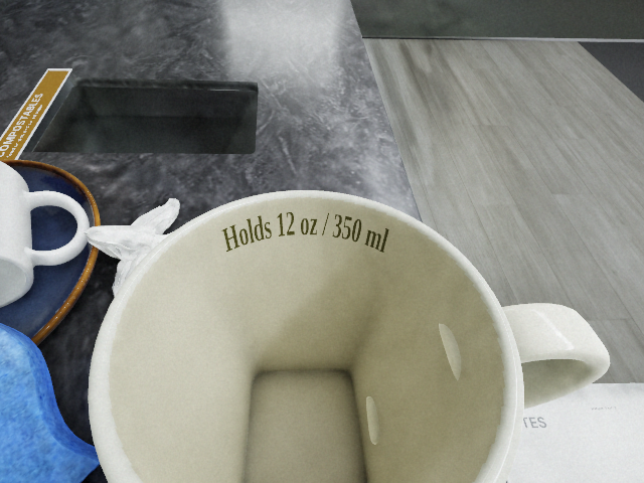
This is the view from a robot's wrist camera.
**the depth at the point at (12, 231)?**
7.8 inches

**the depth at the point at (447, 390)?**
3.3 inches

**the depth at the point at (436, 328)?**
3.7 inches

**the depth at the point at (146, 419)?**
2.6 inches

**the depth at the point at (350, 146)?**
14.5 inches

**the depth at the point at (578, 247)?**
57.4 inches

